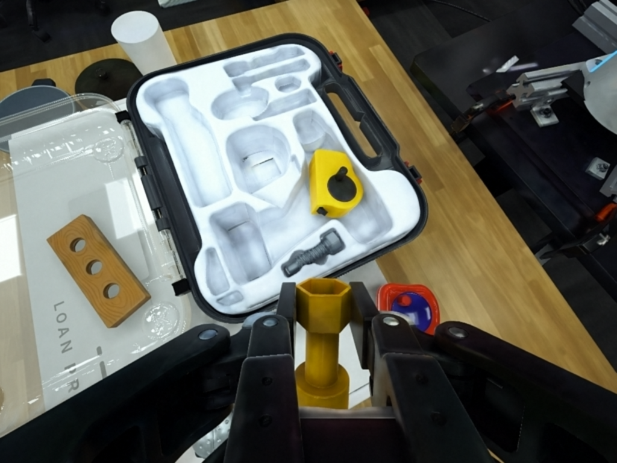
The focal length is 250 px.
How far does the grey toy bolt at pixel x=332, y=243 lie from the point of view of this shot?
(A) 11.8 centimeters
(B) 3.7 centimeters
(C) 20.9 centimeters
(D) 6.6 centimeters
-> C
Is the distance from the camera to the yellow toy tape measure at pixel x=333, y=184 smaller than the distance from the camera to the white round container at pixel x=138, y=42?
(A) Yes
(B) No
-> A
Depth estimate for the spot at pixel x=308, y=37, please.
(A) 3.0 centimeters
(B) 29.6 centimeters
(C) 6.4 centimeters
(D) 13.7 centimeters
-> B
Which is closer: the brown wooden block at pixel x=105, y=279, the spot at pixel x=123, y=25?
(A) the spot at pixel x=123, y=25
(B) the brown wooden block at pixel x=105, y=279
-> B
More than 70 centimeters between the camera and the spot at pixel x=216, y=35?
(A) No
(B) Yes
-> A
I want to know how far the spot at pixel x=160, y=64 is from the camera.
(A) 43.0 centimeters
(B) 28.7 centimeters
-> A
